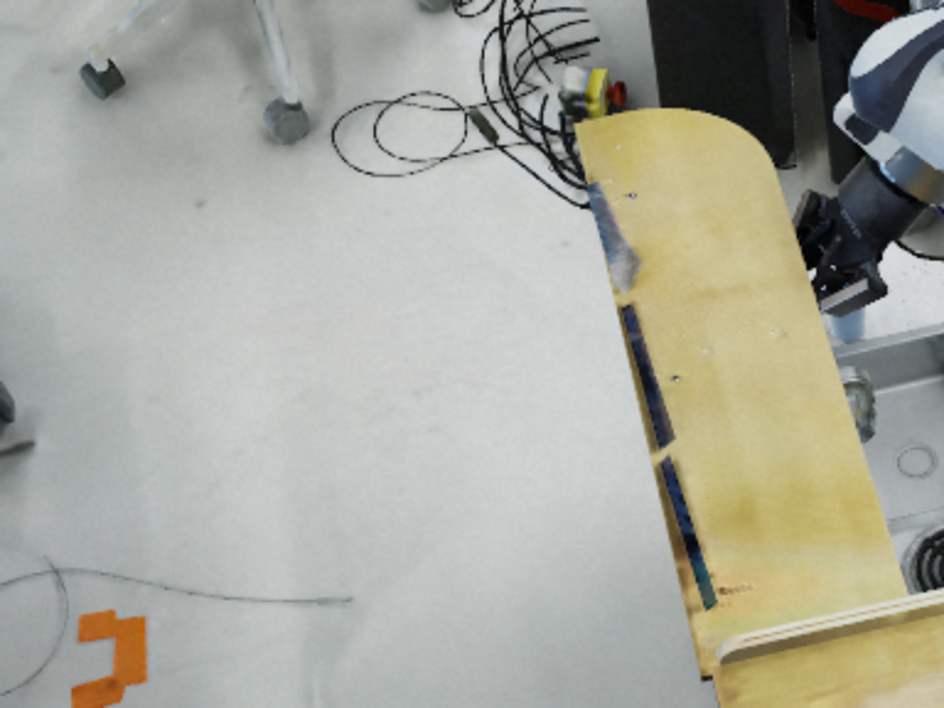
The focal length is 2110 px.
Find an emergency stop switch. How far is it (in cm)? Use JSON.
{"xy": [576, 102], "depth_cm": 338.9}
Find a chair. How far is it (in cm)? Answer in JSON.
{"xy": [291, 119], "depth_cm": 344.8}
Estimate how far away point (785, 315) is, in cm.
185.3
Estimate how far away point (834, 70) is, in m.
3.05
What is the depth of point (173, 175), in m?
3.48
